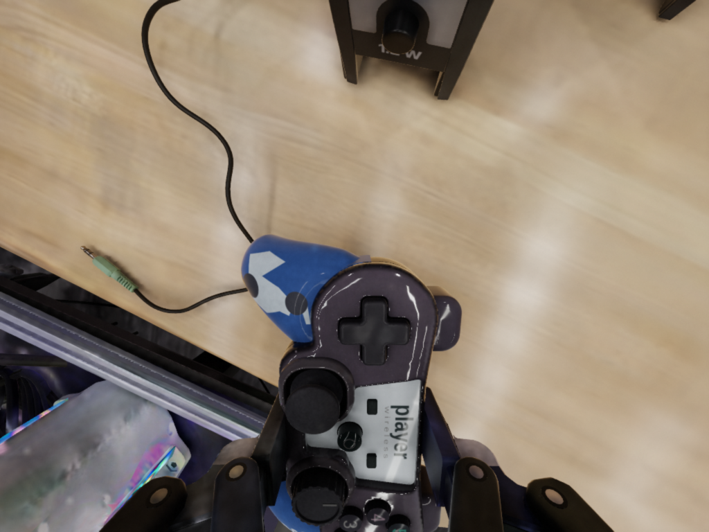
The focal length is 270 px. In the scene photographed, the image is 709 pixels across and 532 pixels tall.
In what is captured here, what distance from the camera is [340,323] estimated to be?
3.64 inches

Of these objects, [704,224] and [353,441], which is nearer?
[353,441]

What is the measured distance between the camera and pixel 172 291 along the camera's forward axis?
203 mm

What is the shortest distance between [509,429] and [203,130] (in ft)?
0.987

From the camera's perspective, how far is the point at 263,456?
0.086 m

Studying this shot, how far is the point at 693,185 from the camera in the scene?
6.08 inches

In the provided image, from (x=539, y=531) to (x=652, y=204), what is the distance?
19.0 cm

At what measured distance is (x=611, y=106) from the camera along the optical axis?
152 millimetres

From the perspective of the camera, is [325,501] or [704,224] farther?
[704,224]

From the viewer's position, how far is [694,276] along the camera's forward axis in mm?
163

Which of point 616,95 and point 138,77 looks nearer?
point 616,95

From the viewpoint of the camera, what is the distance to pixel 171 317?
0.207 metres

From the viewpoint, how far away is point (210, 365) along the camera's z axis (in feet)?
1.622

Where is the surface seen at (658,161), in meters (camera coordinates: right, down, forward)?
(0.177, -0.061, 0.154)

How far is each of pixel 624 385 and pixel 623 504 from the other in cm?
9.5

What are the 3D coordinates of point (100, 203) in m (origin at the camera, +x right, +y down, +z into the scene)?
(-0.189, -0.046, 0.197)

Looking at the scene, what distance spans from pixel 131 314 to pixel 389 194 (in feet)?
5.378
